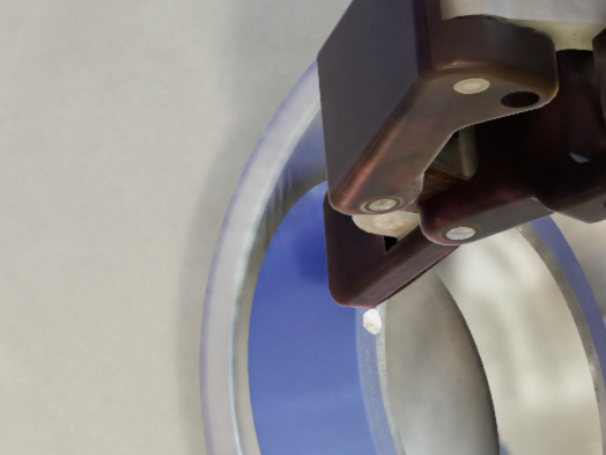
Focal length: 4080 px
### Let me know the depth of point (505, 240). Use centimetres. Round it.
80

### what depth is the blue tape roll at (516, 280) at
Use centimetres. Round it.
81

### Distance of point (177, 164) from the lens (centimetres)? Round it.
86

